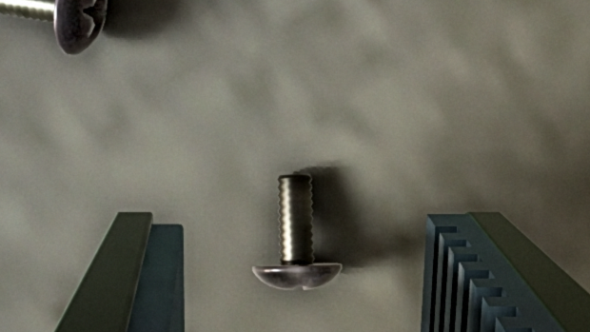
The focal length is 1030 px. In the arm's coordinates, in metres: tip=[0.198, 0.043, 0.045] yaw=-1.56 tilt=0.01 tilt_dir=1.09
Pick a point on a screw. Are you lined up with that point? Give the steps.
Screw: at (297, 217)
Spot straight below the gripper: (296, 275)
Offset right in the image: about 0.001 m
Offset up in the image: about 0.006 m
Image right, in the arm's axes = (cos(yaw), sin(yaw)) = (cos(-1.56), sin(-1.56)) = (0.011, -1.000)
Image up, in the arm's axes = (-sin(yaw), cos(yaw)) = (1.000, 0.011)
Move = offset right * image right + offset up * image up = 0.001 * (0.011, -1.000) + 0.006 * (1.000, 0.011) = (0.006, -0.001) m
New position = tip + move = (0.198, 0.043) + (0.006, -0.001) = (0.204, 0.042) m
Length of the move = sqrt(0.006^2 + (-0.001)^2) = 0.006 m
Lined up (within 0.02 m)? 0.006 < 0.02, so yes
